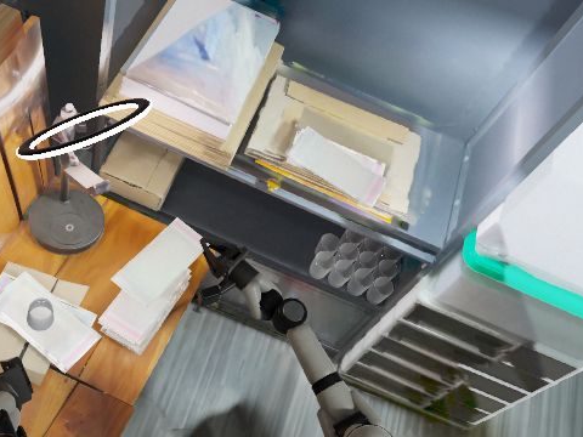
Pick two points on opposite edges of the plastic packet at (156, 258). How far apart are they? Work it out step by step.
Actual size ≈ 9.2 cm
Endpoints: (145, 247), (175, 277)
Apparent size = √((175 - 145)² + (277 - 247)²) = 42 px
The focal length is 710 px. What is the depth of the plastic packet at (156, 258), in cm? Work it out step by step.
Distance = focal length · actual size / apparent size = 710 · 9.2 / 42 = 155.5 cm
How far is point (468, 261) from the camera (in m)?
1.409
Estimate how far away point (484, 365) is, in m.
1.731
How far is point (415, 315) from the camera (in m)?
1.661
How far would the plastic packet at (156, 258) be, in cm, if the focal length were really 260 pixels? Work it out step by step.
Distance = focal length · actual size / apparent size = 260 · 9.2 / 42 = 57.0 cm
